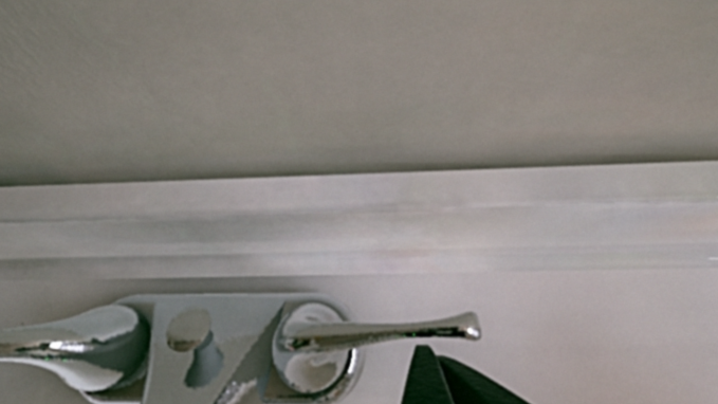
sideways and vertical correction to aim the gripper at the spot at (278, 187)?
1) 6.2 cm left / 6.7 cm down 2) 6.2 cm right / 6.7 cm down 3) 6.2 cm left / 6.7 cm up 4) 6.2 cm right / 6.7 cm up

3

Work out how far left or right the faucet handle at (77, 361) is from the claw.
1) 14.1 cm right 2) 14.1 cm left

2

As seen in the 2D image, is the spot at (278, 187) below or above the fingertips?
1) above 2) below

1

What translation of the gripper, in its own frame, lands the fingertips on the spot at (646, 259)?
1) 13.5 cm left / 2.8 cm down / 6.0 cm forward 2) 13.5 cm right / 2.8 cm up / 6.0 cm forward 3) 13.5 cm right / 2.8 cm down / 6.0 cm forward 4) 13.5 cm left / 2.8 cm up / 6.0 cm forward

2

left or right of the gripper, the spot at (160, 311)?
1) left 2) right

1

